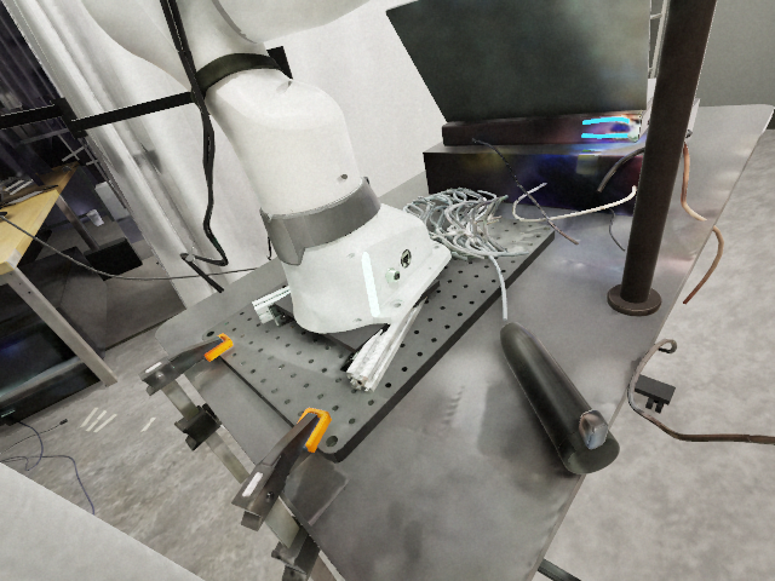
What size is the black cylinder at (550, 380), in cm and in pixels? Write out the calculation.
Real span ≈ 14.4 cm
Edge pixels: (517, 321), (600, 469)
Span in the image = sqrt((600 - 517)^2 + (469 - 321)^2) = 170 px
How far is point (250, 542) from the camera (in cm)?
116.6
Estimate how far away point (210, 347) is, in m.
0.465
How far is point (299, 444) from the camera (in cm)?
31.9
